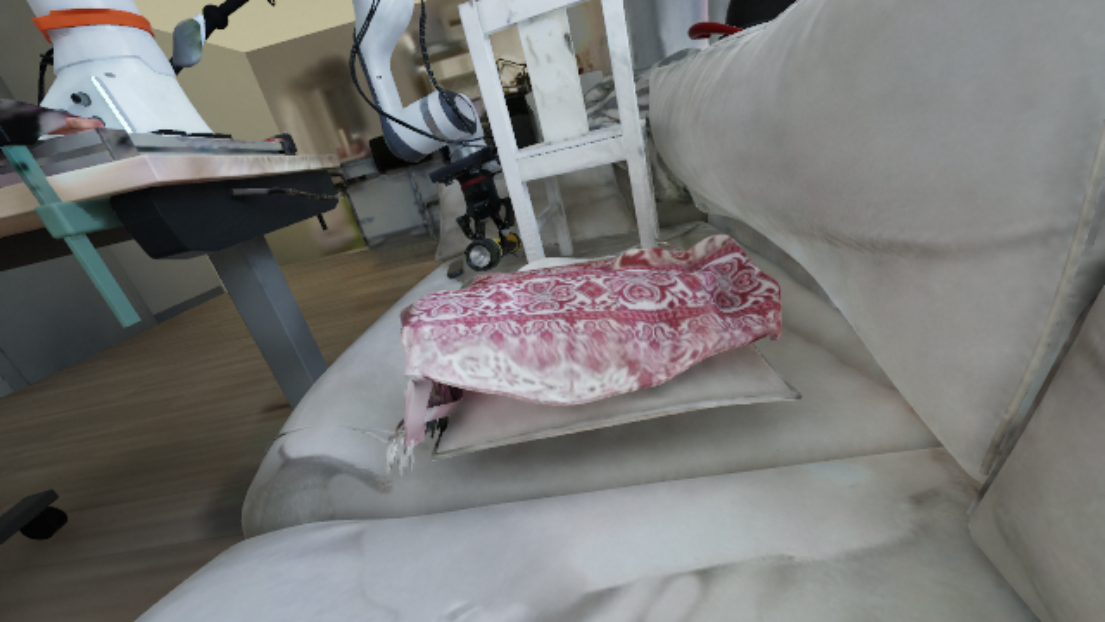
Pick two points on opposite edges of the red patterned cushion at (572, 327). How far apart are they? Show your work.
Real size ~ 34.2 cm
Endpoints: (405, 387), (754, 263)
Size in pixels = sqrt((754 - 405)**2 + (387 - 263)**2) = 370 px
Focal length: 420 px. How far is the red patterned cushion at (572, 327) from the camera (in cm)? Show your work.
Distance = focal length * real size / size in pixels = 420 * 34.2 / 370 = 38.8 cm
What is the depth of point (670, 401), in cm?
38.1
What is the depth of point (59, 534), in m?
1.14
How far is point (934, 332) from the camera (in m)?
0.31
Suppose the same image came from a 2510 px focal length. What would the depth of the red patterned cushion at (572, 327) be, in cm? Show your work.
Distance = focal length * real size / size in pixels = 2510 * 34.2 / 370 = 232.0 cm
